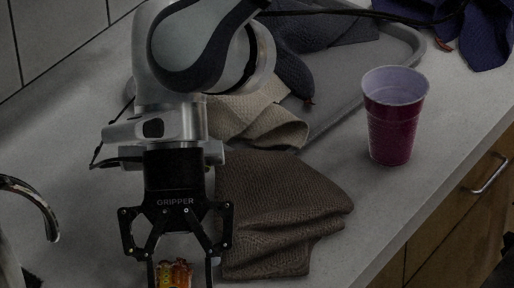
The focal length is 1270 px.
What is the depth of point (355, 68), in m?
1.923
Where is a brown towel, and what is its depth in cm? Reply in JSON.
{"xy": [290, 220], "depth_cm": 161.1}
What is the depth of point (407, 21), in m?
1.445
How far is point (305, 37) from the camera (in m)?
1.935
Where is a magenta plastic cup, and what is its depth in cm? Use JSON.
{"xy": [398, 125], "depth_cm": 168.7}
